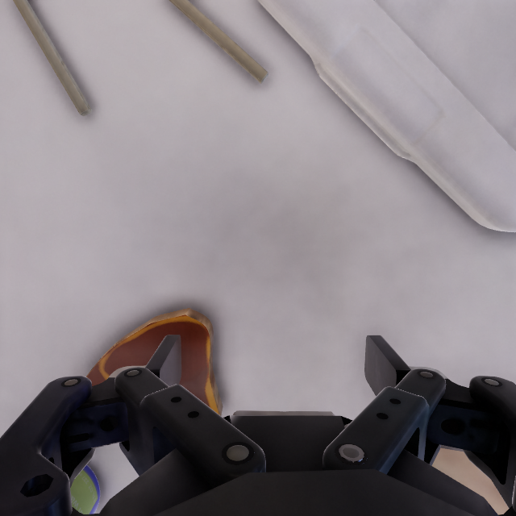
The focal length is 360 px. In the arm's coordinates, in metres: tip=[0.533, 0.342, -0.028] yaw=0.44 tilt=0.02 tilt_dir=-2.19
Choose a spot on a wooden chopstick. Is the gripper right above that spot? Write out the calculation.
Wooden chopstick: pixel (76, 93)
Where the gripper would land: (272, 334)
Offset right in the image ≈ -0.094 m
Offset up in the image ≈ 0.122 m
Image right, in the arm's axes = (cos(yaw), sin(yaw)) = (cos(0.44), sin(0.44)) = (0.905, 0.426)
Image up, in the arm's axes = (-sin(yaw), cos(yaw)) = (-0.426, 0.905)
Move = offset right × image right + offset up × image up = -0.094 × (0.905, 0.426) + 0.122 × (-0.426, 0.905) = (-0.137, 0.070) m
New position = tip + move = (0.533, 0.342) + (-0.137, 0.070) = (0.396, 0.412) m
Length of the move = √((-0.137)² + 0.070²) = 0.154 m
Lined up (within 0.02 m)? 0.154 ≥ 0.02, so no
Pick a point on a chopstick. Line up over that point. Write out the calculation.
Chopstick: pixel (219, 39)
Where the gripper would land: (272, 334)
Offset right in the image ≈ -0.026 m
Offset up in the image ≈ 0.145 m
Image right, in the arm's axes = (cos(yaw), sin(yaw)) = (cos(0.44), sin(0.44)) = (0.905, 0.426)
Image up, in the arm's axes = (-sin(yaw), cos(yaw)) = (-0.426, 0.905)
Move = offset right × image right + offset up × image up = -0.026 × (0.905, 0.426) + 0.145 × (-0.426, 0.905) = (-0.085, 0.120) m
New position = tip + move = (0.533, 0.342) + (-0.085, 0.120) = (0.448, 0.462) m
Length of the move = √((-0.085)² + 0.120²) = 0.147 m
Lined up before moving (within 0.02 m)? 0.147 ≥ 0.02, so no
